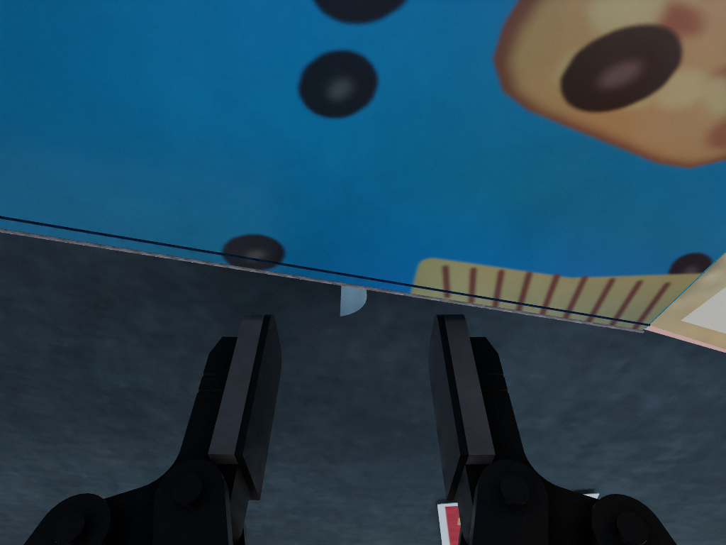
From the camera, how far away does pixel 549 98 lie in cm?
6.2

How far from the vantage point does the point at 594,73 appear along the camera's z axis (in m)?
0.060

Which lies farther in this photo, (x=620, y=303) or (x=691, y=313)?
(x=691, y=313)

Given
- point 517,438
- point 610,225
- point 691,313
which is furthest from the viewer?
point 691,313

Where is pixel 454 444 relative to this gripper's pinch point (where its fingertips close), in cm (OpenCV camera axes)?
(2.0, 1.4, -2.5)

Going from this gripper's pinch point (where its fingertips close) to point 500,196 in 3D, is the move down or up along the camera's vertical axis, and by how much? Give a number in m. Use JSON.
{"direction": "up", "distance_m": 0.031}

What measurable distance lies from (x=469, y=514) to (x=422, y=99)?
75 millimetres

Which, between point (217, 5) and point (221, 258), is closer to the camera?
point (217, 5)

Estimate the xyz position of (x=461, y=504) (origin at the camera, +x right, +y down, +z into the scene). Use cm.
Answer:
(2.0, 4.7, 9.9)

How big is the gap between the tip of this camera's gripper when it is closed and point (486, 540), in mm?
53

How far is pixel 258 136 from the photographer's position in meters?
0.065

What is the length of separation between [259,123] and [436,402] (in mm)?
82

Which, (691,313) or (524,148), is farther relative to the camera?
(691,313)

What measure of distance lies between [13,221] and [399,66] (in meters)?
0.062

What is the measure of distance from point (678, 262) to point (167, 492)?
97mm

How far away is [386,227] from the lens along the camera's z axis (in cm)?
7.6

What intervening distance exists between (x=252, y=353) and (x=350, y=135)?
0.200 ft

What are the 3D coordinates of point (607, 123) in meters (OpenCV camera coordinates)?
(0.033, -0.020, 0.064)

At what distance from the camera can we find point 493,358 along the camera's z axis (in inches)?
4.42

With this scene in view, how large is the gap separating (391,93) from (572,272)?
0.046 m

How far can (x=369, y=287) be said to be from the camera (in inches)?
3.37

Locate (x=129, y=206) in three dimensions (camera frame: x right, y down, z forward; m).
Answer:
(-0.035, -0.010, 0.073)

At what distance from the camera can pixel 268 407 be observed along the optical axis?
115 mm

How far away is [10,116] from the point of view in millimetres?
63

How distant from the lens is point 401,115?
63 mm

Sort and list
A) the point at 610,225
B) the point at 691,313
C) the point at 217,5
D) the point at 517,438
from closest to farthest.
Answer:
the point at 217,5 < the point at 610,225 < the point at 517,438 < the point at 691,313

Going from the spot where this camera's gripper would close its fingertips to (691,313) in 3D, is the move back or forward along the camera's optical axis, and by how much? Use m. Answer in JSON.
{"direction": "forward", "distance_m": 0.041}
